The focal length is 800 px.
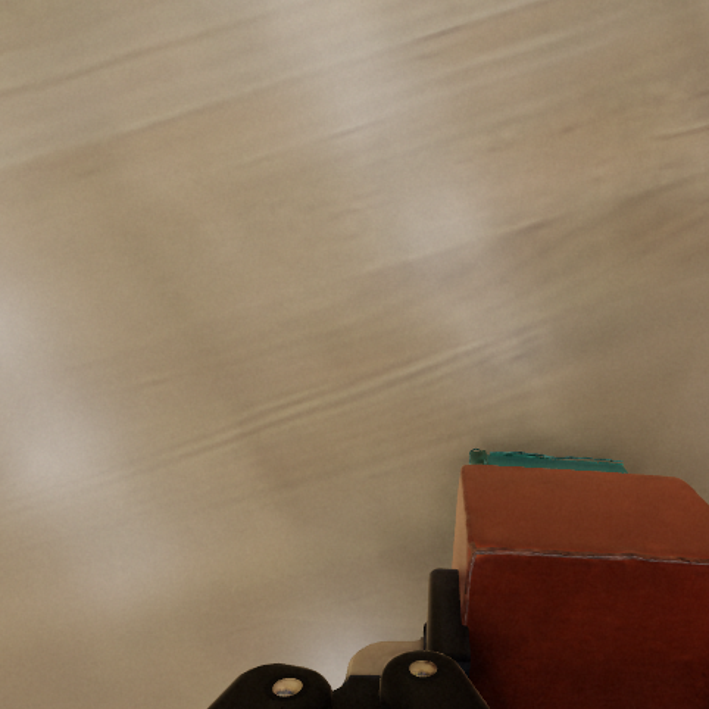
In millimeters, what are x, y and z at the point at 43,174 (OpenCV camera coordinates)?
(-80, -46, 231)

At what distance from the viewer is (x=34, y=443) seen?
0.241m

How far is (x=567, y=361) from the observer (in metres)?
0.221

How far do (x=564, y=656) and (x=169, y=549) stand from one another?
0.146m

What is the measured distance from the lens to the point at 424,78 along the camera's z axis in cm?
21.6

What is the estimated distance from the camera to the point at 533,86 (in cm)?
21.3

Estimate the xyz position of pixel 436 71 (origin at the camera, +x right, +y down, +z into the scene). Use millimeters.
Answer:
(23, -72, 216)

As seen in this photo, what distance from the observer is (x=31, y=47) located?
0.744ft

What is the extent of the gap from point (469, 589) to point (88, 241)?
0.154m

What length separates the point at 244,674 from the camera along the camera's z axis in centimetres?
10.8

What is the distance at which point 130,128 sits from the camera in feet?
0.744

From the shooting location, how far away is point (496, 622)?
0.126m

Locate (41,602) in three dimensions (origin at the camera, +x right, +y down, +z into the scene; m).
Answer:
(-0.093, 0.076, 0.248)

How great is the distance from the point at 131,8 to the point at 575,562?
18.0cm

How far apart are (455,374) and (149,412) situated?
0.088 meters

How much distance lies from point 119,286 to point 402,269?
0.077 meters

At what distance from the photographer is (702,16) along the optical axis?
20.6 cm
